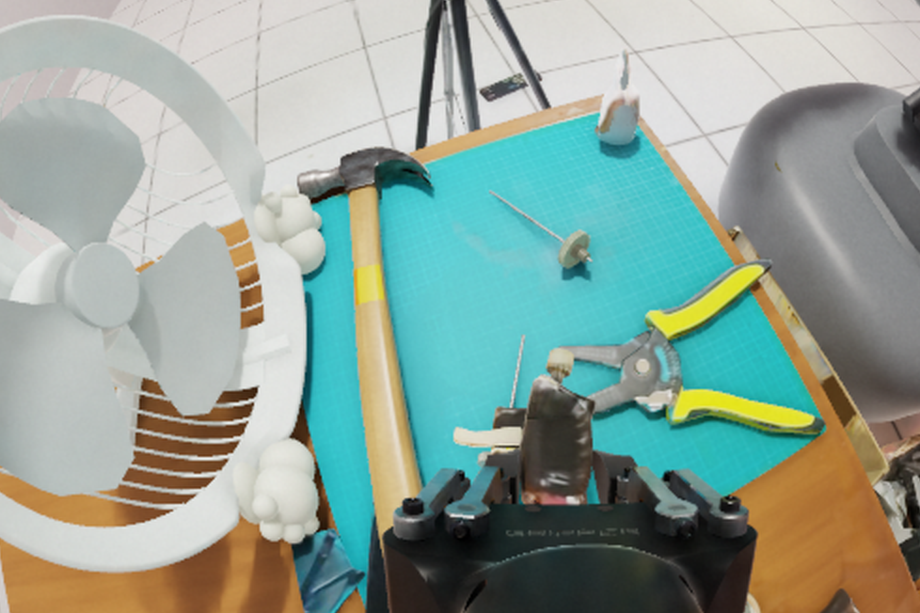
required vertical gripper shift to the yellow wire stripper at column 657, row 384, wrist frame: up 2 centimetres
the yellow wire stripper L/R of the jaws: right
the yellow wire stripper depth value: 29 centimetres
